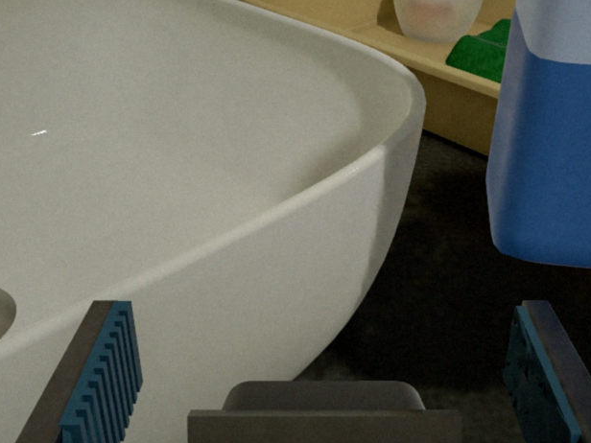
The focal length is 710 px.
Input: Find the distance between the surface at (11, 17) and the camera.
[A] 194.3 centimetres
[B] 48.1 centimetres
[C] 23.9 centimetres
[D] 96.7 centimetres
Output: B
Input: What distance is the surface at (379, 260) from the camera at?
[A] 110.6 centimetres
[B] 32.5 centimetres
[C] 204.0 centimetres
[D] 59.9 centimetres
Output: B
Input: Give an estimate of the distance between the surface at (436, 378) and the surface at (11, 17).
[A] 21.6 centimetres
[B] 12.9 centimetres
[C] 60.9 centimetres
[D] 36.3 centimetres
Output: D
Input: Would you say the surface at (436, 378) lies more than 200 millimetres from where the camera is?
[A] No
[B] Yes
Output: B
